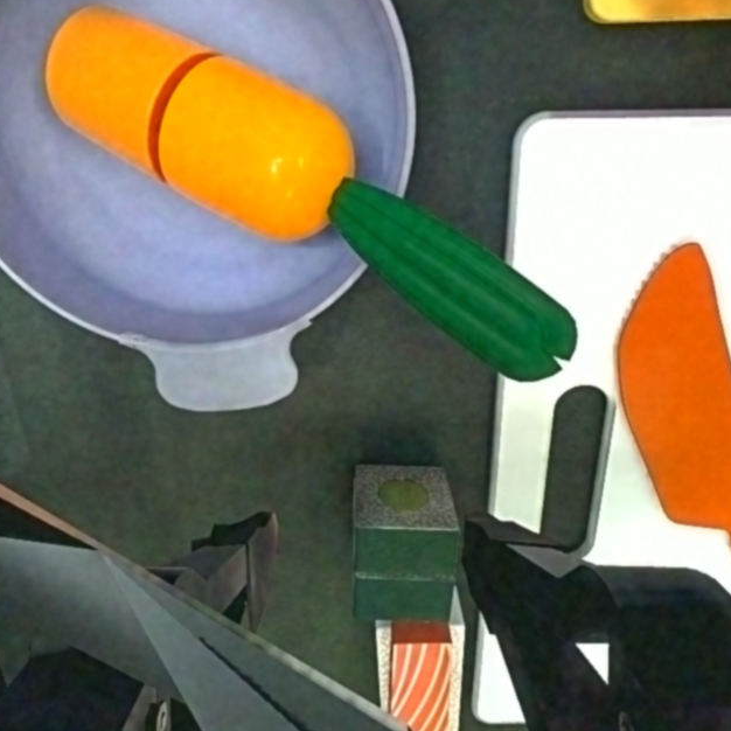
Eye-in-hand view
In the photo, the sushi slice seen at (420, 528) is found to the right of the gripper.
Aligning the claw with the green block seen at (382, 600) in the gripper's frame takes 0.7 cm right and 4.1 cm down.
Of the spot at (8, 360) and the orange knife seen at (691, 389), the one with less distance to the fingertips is the orange knife.
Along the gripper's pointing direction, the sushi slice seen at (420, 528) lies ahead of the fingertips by 3.3 cm.
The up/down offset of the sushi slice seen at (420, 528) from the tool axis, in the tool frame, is 1.0 cm down.
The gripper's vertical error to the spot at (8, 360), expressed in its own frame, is 4.5 cm up.
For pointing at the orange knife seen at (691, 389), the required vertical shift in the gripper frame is up.
